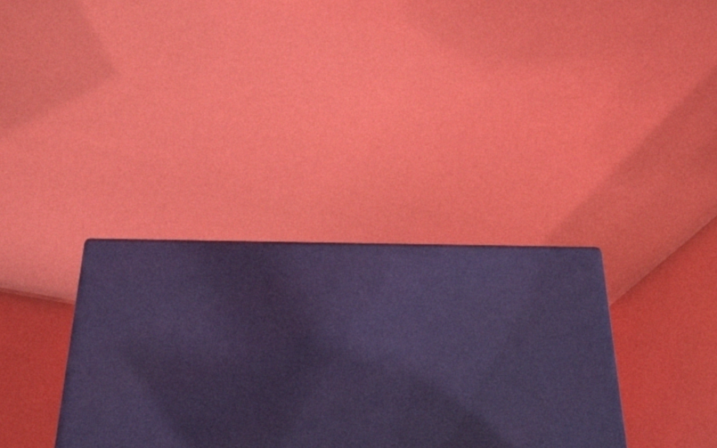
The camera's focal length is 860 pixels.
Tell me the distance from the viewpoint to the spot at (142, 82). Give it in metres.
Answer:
Depth: 0.23 metres.
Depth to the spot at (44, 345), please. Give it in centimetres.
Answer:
29 centimetres.
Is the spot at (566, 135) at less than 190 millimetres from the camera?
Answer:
no
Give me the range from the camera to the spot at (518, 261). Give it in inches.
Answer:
It's 4 inches away.
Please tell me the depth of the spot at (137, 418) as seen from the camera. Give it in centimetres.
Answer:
The spot at (137, 418) sits about 9 centimetres away.
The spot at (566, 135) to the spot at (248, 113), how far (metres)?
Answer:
Looks like 0.10 metres.
